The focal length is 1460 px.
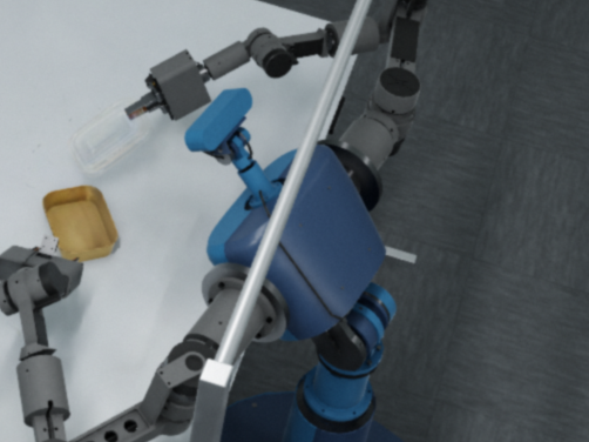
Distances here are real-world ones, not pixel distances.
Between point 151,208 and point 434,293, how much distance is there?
122.1cm

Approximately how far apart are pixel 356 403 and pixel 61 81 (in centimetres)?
94.0

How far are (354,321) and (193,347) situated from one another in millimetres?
410

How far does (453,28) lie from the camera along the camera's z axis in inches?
183.46

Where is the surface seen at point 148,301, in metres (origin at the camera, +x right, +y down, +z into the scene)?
(-0.275, 0.151, 2.772)

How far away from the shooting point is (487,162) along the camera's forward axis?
428.3 cm

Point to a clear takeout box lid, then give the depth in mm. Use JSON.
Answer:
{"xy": [101, 147], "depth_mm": 2887}

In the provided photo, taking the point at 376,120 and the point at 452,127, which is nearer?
the point at 376,120

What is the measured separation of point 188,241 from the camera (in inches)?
113.45

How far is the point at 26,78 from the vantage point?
3.12 meters

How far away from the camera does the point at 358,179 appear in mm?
2707

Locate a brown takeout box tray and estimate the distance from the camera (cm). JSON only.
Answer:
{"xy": [89, 238], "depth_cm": 284.7}

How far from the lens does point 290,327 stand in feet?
8.42

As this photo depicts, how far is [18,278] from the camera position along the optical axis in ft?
7.84

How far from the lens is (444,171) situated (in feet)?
13.90

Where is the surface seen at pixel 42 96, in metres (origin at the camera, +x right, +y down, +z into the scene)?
(-0.528, -0.260, 3.086)

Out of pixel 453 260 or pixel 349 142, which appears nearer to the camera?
pixel 349 142

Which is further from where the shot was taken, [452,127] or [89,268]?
[452,127]

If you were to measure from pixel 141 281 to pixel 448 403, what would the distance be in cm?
117.8
